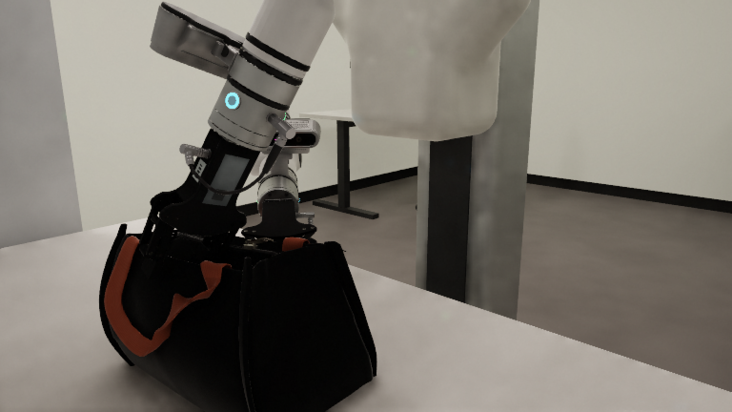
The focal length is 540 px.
[INFO] camera range to the spot at (329, 349) (cm): 52
[INFO] depth order the spot at (19, 253) vs the spot at (665, 400) - farther: spot at (19, 253)
[INFO] camera-to-spot at (303, 375) distance (cm): 49
[INFO] the spot at (152, 294) vs the spot at (445, 89) nearer camera: spot at (152, 294)
[INFO] estimated depth of the spot at (427, 234) (cm): 108
